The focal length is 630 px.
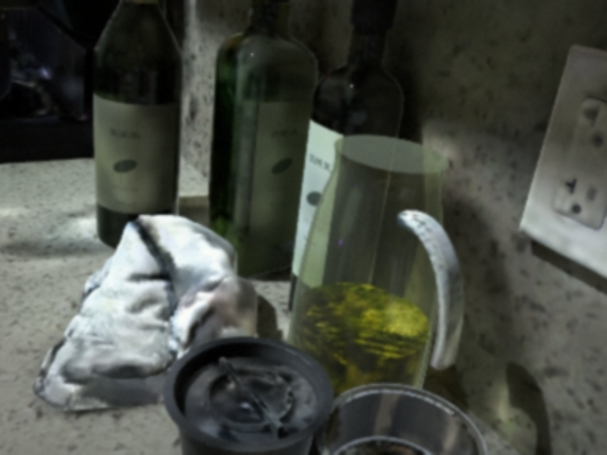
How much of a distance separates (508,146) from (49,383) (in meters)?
0.335

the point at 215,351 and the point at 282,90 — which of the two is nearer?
the point at 215,351

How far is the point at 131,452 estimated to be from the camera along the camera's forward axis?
384mm

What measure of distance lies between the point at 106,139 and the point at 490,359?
1.232 ft

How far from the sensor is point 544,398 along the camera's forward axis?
1.303 feet

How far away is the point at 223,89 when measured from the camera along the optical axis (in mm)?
543

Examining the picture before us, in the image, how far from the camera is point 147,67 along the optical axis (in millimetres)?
538

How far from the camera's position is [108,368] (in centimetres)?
42.6

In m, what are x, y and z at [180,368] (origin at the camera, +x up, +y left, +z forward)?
(-0.084, 0.072, 0.372)

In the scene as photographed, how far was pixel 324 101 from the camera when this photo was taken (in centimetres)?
45.3

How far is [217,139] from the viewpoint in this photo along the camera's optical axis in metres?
0.567

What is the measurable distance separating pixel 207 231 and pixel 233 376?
15.7 centimetres

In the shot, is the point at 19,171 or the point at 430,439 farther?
the point at 19,171

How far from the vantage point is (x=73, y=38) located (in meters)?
0.830

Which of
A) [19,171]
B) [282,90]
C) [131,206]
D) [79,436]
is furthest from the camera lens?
[19,171]

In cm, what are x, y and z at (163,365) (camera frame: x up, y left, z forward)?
(-9.8, 9.9, 44.6)

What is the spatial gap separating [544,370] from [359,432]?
12.4 cm
